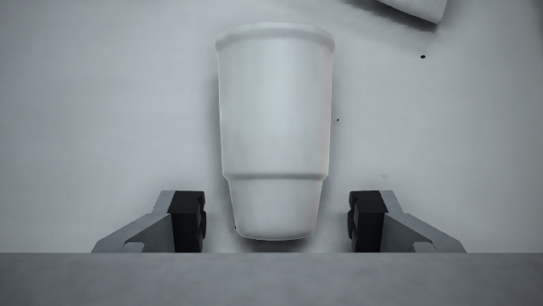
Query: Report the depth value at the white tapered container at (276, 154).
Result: 14.8cm.
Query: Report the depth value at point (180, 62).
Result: 19.5cm.
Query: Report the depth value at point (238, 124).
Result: 15.2cm.
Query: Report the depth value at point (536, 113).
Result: 18.9cm.
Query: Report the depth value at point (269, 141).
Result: 14.8cm.
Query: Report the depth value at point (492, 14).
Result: 20.1cm.
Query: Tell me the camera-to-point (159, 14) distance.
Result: 20.1cm.
